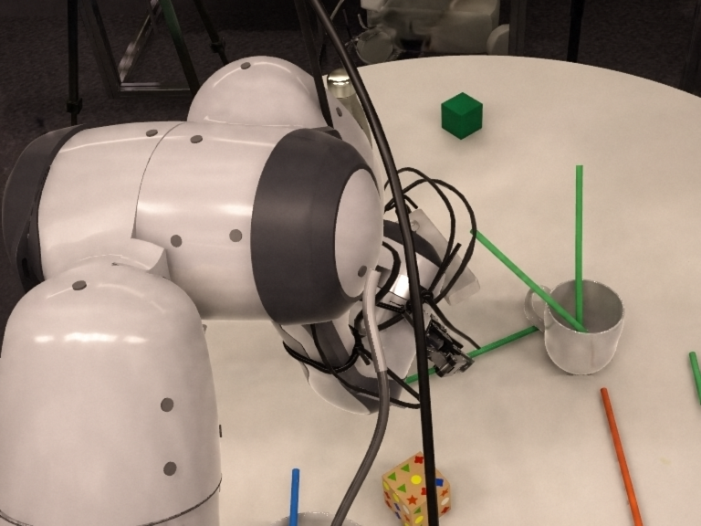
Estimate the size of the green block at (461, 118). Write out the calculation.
Physical size ≈ 8.1 cm
Edge pixels: (461, 92), (461, 139)
Size in pixels = 139 - 92 = 47 px
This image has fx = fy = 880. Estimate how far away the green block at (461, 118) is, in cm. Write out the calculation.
Distance = focal length · physical size / size in pixels = 880 · 8.1 / 47 = 151.7 cm
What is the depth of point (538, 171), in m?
1.391
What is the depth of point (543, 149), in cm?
142.9
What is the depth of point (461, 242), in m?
1.290
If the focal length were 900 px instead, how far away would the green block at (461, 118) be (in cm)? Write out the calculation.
Distance = focal length · physical size / size in pixels = 900 · 8.1 / 47 = 155.1 cm
